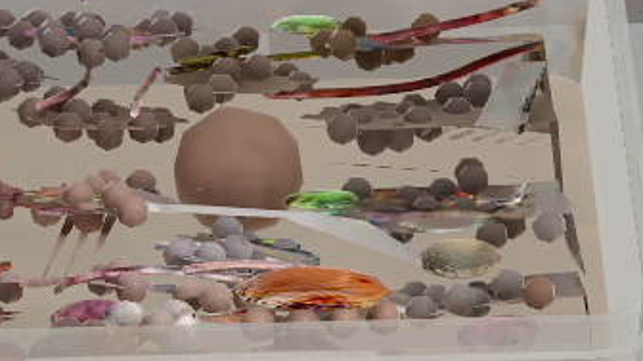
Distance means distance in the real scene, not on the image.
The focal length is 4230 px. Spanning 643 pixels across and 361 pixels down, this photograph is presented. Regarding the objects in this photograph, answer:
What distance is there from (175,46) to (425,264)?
8.1 cm

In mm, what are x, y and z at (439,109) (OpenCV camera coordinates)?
(22, -13, 794)

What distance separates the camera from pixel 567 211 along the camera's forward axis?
29.78 inches

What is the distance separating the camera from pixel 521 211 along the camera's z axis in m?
0.759

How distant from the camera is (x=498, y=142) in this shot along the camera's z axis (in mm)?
785

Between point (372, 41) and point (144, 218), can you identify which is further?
point (372, 41)

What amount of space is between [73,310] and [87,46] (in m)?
0.094

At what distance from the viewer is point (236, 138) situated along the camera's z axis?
769 mm

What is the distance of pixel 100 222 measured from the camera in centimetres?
76.0

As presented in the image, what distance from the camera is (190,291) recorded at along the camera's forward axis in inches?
28.73

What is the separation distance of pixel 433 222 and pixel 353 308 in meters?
0.066

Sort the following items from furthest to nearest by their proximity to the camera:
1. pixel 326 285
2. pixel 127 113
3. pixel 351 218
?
pixel 127 113 → pixel 351 218 → pixel 326 285

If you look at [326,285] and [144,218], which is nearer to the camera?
[326,285]

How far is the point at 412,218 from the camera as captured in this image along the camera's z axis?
76.3 cm

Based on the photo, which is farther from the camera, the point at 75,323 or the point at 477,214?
the point at 477,214

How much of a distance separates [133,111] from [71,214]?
0.028 m

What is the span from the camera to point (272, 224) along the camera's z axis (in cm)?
77.8

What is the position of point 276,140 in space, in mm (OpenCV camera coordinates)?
(-8, -7, 771)

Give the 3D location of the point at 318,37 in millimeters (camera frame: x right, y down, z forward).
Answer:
(-1, -28, 816)

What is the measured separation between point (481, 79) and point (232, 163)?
0.189 ft

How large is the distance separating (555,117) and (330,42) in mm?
52

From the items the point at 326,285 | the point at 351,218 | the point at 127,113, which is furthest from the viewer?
the point at 127,113

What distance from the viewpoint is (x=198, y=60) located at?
802 millimetres
